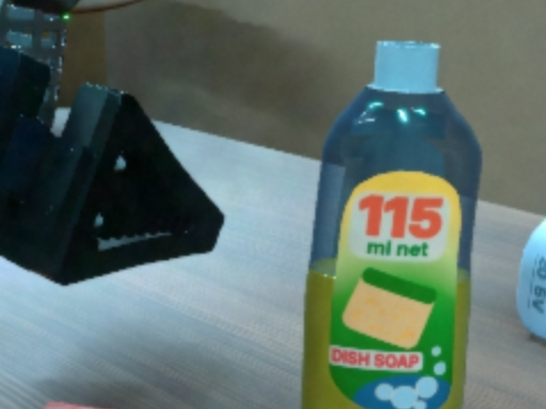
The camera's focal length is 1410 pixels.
Would you say the container at (x=364, y=263) or point (x=304, y=33) is farther from the camera? -> point (x=304, y=33)
depth from camera for point (x=145, y=90)
Give it in centimetres. -> 142.2
Tell me if point (x=362, y=261) is farther away than point (x=119, y=298). Write 1 for yes and 0 for no. -> 0
Not the pixel distance, the real one: how far is point (x=145, y=90) from the container at (x=364, y=263), in centimetres? -> 92.4
Point (x=119, y=298) from point (x=362, y=261), distance, in centimetres? -> 25.5
In this picture, how far from the camera is point (x=202, y=245), in centimetres? -> 52.3
